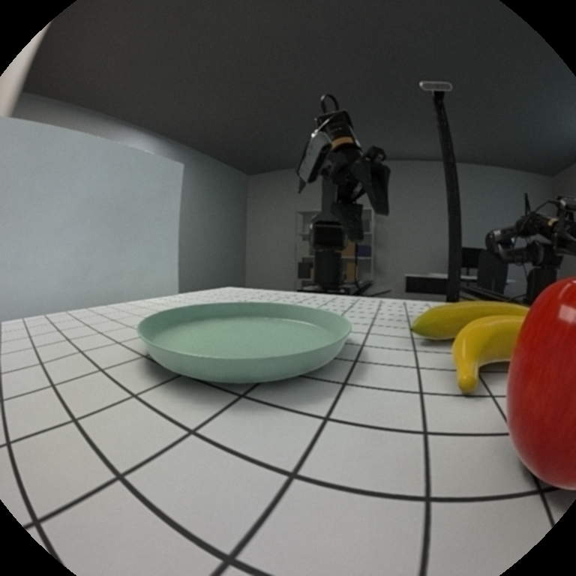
### Quick one: depth of pixel (x=315, y=311)? Answer in millimeters. Number only.
272

### Is the light green plate at (x=233, y=331) or pixel (x=427, y=81) the nearer one?
light green plate at (x=233, y=331)

### which one is more distant pixel (x=378, y=385) or pixel (x=17, y=331)
pixel (x=17, y=331)

### Can you tell how much farther the camera is from pixel (x=113, y=333) than from pixel (x=232, y=484)? Answer in millimeters. Number only.
149

### How far away does pixel (x=164, y=303) sit from the point where this was shot? Answer in millimeters. Number only.
402

### Pixel (x=232, y=484) to the light green plate at (x=233, y=331), how far? Answer in millimeters. Number only.
184

### Using depth, how far is pixel (x=164, y=303) from pixel (x=427, y=81)? Answer in millimeters. Number only.
831

